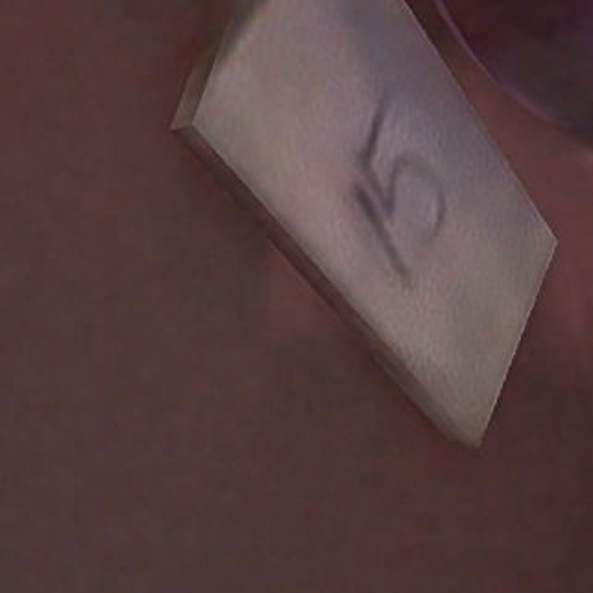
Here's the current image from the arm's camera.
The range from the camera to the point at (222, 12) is 22 cm.
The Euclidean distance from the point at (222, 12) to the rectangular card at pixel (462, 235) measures 8 cm.
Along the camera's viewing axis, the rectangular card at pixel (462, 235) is 26 cm out.
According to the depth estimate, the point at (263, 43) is 22 cm from the camera.
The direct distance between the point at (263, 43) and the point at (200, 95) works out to 2 cm.
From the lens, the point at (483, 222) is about 27 cm away.
